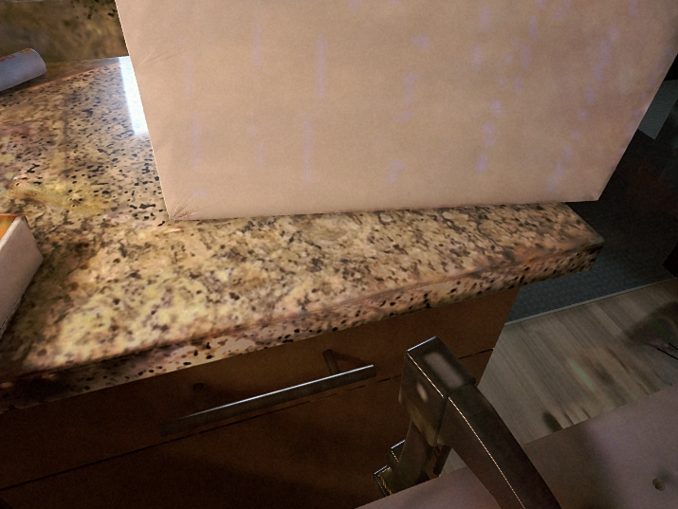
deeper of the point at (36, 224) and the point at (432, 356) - the point at (36, 224)
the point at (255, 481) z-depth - 23.5 inches
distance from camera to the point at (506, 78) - 14.0 inches
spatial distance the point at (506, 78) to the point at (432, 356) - 9.7 inches
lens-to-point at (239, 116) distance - 13.7 inches
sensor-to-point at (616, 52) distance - 13.9 inches
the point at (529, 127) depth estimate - 15.3 inches
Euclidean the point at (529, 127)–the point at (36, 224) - 15.9 inches
